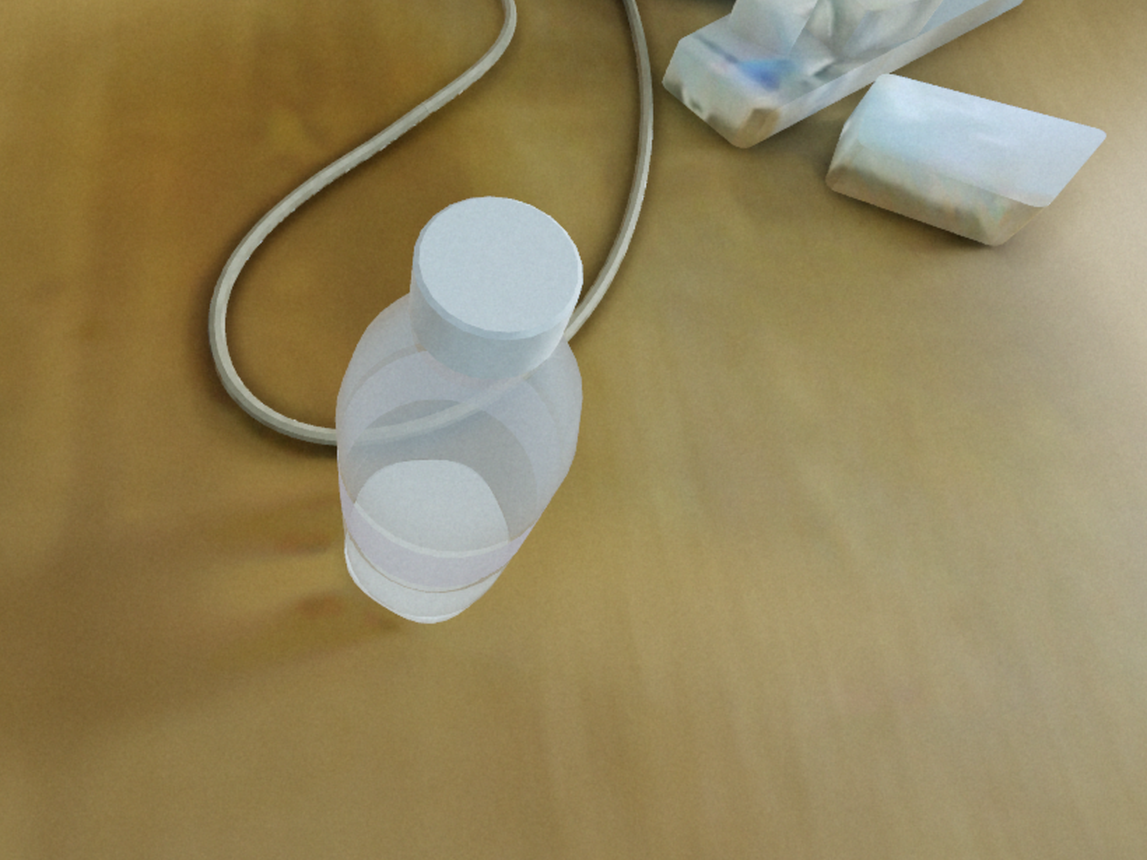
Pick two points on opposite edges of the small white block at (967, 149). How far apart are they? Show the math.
Real size ≈ 8.0 cm
Endpoints: (946, 230), (981, 97)
Size in pixels = sqrt((981 - 946)^2 + (230 - 97)^2) = 138 px
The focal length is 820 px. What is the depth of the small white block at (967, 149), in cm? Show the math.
Depth = focal length * real size / size in pixels = 820 * 8.0 / 138 = 47.5 cm
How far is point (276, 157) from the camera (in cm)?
42.5
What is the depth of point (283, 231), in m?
0.41
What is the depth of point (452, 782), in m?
0.31
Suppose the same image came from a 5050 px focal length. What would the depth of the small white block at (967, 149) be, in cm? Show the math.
Depth = focal length * real size / size in pixels = 5050 * 8.0 / 138 = 292.8 cm
